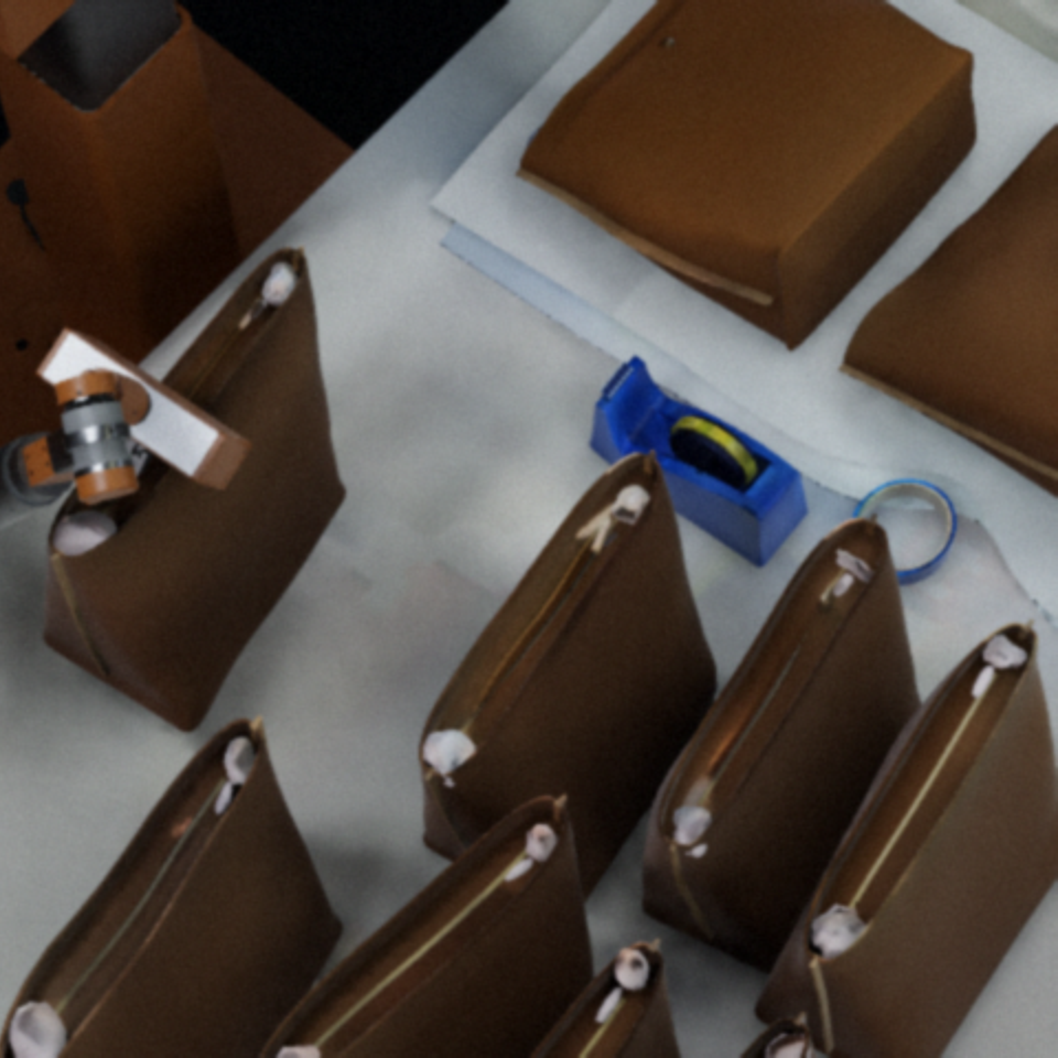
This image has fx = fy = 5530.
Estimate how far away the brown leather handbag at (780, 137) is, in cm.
491.6
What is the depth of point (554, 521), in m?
4.79
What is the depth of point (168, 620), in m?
4.53
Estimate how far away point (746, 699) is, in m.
4.42
